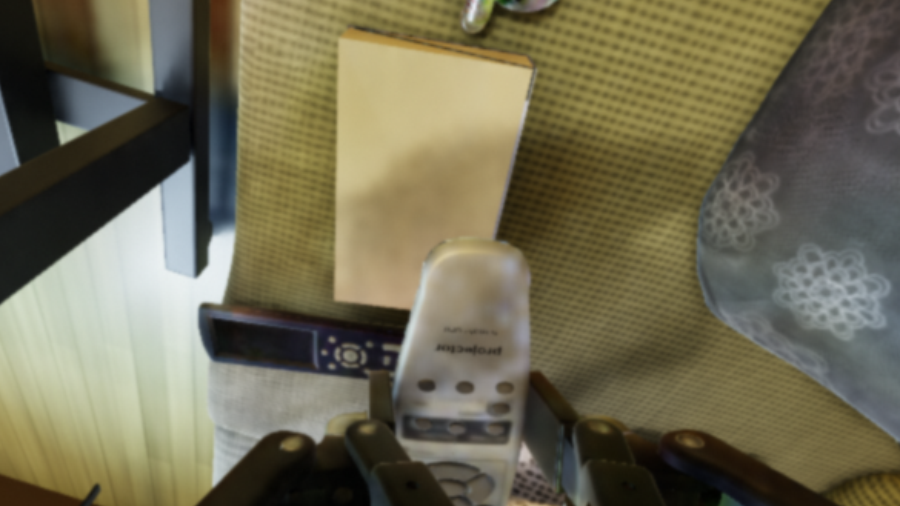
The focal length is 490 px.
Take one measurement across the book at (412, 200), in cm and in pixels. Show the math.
Actual size ~ 17.1 cm
Edge pixels: (395, 307), (440, 40)
Apparent size = sqrt((440 - 395)**2 + (307 - 40)**2) = 271 px
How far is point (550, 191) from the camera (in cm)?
33.0
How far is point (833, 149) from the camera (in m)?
0.239
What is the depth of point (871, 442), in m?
0.419
